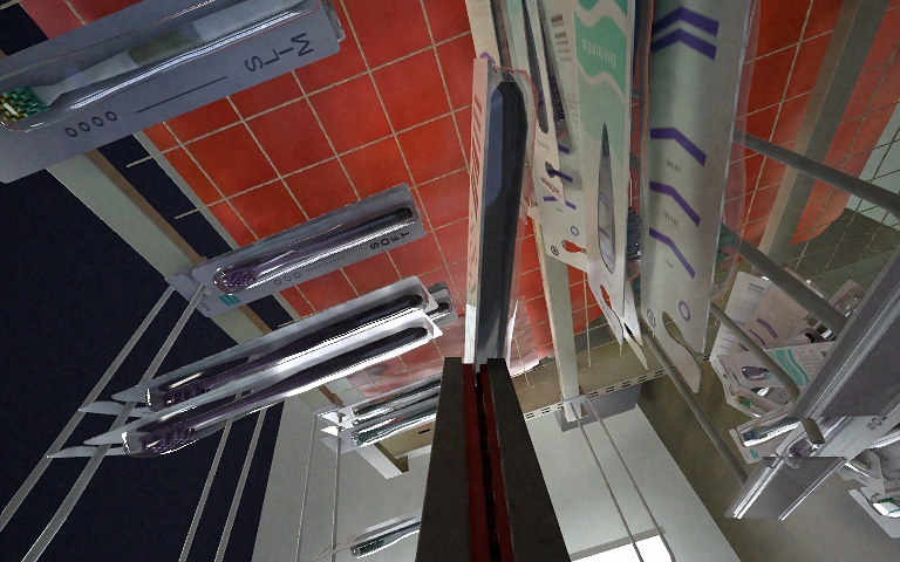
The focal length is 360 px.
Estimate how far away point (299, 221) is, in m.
0.450
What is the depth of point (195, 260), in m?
0.347
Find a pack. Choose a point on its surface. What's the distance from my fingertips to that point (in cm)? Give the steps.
Where the fingertips would meet: pixel (473, 397), depth ≈ 9.8 cm
Pack: pixel (302, 249), depth ≈ 31.5 cm
Forward = object depth − fingertip depth = 31.5 − 9.8 = 21.7 cm
Right of the fingertips ≈ -13.6 cm
Down from the fingertips ≈ -5.9 cm
Total distance = √(forward² + right² + down²) = √(21.7² + (-13.6)² + (-5.9)²) = 26.3 cm
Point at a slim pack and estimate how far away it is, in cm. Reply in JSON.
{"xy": [693, 169], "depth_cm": 10.8}
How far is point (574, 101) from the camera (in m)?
0.178
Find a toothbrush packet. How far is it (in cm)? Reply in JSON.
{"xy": [500, 144], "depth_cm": 7.0}
